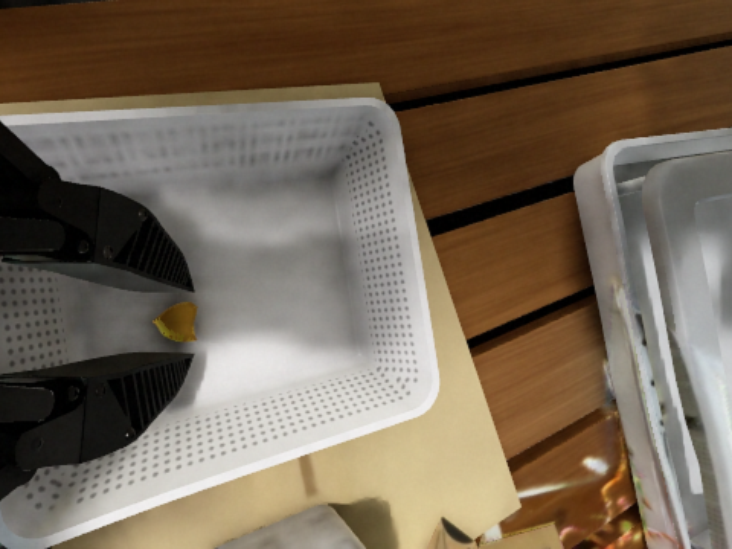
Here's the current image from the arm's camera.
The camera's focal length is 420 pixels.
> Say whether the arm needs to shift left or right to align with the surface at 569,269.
Right.
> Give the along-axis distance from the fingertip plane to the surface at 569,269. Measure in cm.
Approximately 12.0 cm.
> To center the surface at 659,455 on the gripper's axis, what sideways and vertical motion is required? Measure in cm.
Right 25.1 cm; down 7.7 cm.
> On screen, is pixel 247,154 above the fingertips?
Yes.
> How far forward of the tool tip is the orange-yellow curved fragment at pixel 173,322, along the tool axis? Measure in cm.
Approximately 0.5 cm.
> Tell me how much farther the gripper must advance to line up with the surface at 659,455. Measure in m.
Approximately 0.114 m.
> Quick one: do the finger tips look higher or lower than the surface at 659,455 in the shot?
Higher.
